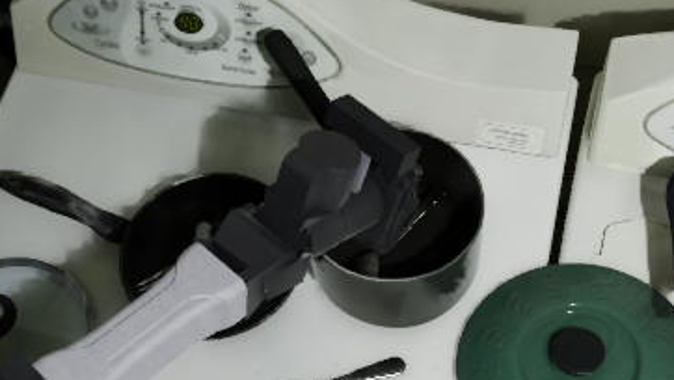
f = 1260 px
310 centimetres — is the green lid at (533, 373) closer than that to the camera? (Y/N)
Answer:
Y.
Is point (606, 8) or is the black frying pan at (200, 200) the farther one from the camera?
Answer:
Point (606, 8).
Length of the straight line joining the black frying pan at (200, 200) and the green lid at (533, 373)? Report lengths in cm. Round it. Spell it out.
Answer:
Forty-two centimetres.
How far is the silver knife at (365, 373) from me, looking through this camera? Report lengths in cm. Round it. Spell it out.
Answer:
One hundred thirty-one centimetres.
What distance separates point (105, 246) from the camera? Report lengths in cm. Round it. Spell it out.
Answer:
One hundred forty-one centimetres.
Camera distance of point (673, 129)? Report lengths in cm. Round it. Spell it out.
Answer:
One hundred thirty-seven centimetres.
